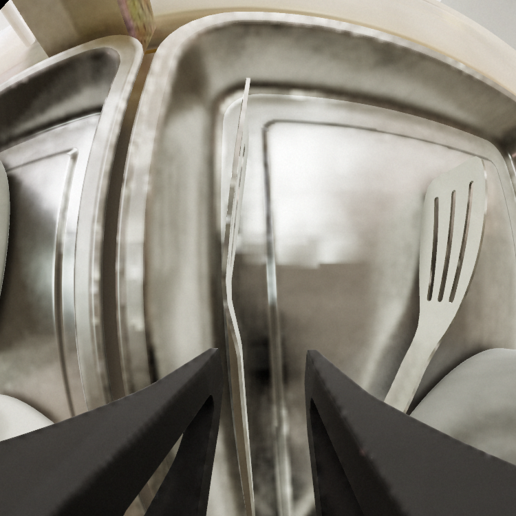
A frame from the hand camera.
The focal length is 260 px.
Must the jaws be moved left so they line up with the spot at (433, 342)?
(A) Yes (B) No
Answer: (B) No
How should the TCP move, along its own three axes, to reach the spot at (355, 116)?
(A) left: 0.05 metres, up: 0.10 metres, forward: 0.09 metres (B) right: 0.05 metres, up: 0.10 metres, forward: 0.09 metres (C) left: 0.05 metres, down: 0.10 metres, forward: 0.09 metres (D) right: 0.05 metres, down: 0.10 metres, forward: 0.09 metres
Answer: (B) right: 0.05 metres, up: 0.10 metres, forward: 0.09 metres
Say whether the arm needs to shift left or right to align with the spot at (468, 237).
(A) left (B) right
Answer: (B) right
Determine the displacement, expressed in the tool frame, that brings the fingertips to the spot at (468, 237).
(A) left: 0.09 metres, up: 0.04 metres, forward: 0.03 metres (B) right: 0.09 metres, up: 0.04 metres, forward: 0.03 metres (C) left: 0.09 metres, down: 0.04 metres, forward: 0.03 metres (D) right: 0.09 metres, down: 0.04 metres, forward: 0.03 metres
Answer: (B) right: 0.09 metres, up: 0.04 metres, forward: 0.03 metres
